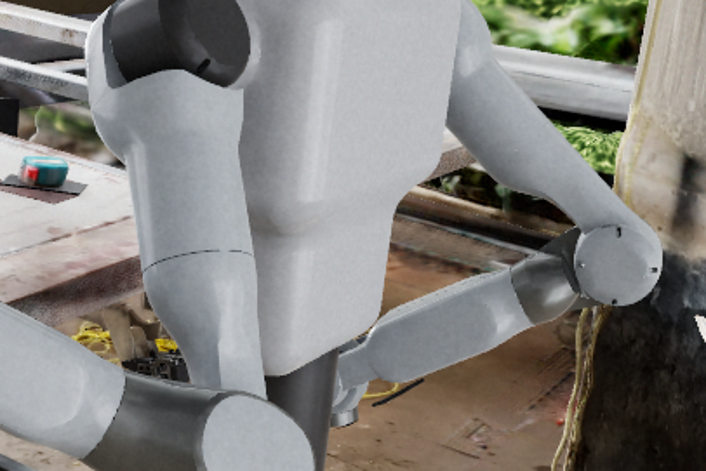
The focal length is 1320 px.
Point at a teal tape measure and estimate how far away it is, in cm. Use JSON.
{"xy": [32, 167], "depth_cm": 179.3}
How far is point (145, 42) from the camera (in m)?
1.04
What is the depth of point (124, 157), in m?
1.05
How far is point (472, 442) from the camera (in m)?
3.41
